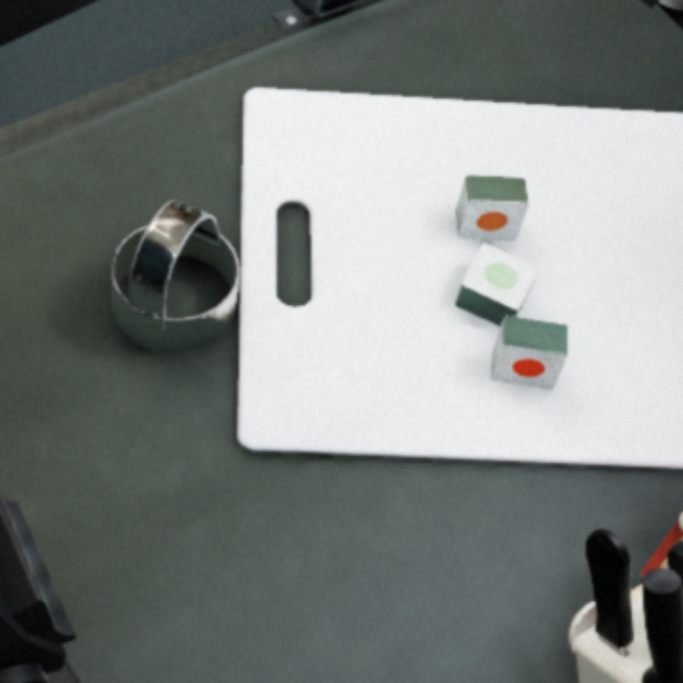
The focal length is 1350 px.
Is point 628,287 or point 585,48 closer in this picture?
point 628,287

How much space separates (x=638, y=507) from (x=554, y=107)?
297 mm

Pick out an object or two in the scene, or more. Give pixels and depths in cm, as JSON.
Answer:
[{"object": "round steel biscuit cutter", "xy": [158, 247], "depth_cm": 73.4}]

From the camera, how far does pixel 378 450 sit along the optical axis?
2.483 feet

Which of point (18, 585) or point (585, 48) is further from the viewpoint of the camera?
point (585, 48)

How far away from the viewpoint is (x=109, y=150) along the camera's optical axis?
33.89 inches

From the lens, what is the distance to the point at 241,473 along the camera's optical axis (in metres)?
0.745

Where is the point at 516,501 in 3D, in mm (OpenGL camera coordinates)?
(96, -88, -758)

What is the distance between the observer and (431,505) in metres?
0.749

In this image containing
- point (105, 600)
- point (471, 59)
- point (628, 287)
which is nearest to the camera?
point (105, 600)

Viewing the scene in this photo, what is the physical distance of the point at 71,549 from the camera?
0.708 metres

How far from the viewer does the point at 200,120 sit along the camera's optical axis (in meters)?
0.885

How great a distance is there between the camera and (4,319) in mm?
780

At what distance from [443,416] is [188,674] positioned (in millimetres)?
204

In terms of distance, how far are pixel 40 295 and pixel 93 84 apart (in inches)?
14.79

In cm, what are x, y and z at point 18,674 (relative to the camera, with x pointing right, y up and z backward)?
(-12.5, -12.9, -52.5)

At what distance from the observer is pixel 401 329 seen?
0.804 metres

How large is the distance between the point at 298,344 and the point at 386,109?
20.2cm
